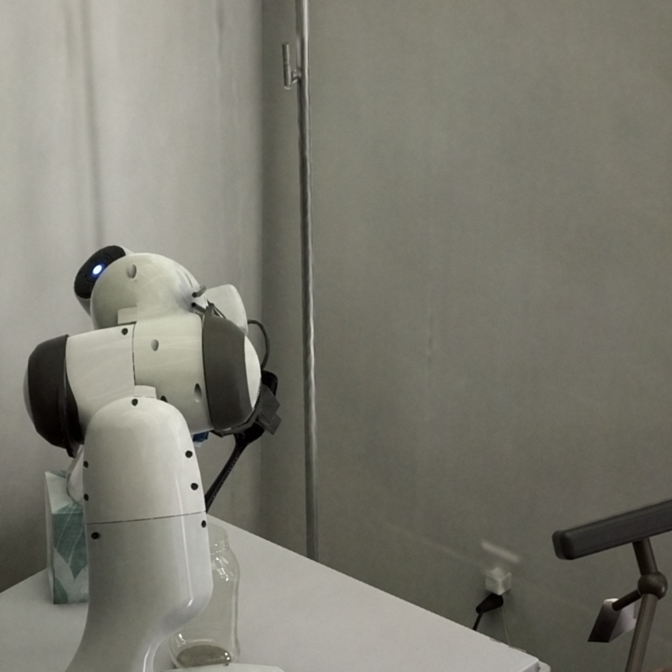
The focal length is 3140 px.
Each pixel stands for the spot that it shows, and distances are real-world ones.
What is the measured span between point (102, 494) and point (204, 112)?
1525mm

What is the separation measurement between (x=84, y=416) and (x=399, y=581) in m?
1.675

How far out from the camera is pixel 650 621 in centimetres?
305.0

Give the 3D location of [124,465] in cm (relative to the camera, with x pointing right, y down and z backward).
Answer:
(-18.8, 11.5, -279.1)

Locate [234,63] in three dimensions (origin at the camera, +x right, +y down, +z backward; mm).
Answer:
(-138, -371, -4275)

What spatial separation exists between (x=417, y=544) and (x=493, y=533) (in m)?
0.148

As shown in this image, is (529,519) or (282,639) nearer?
(282,639)

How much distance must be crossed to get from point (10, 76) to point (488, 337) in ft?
2.439

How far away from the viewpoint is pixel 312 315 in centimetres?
400.1

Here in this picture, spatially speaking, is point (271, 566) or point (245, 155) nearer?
point (271, 566)

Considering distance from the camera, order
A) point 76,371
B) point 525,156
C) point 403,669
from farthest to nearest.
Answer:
1. point 525,156
2. point 403,669
3. point 76,371

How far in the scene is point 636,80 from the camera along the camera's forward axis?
3.902m

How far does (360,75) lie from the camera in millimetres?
4206

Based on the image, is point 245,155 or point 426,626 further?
point 245,155

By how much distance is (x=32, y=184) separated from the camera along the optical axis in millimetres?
4036

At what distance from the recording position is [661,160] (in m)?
3.918

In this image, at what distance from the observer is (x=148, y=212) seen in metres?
4.228

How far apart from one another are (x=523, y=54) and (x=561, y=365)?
0.423 metres

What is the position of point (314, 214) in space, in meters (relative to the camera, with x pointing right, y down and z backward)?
(-0.030, -0.169, -4.351)

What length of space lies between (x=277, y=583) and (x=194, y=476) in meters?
1.138

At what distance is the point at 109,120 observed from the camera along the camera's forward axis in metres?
4.112

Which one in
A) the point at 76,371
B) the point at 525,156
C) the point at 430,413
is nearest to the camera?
the point at 76,371

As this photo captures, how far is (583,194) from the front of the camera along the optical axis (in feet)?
13.187
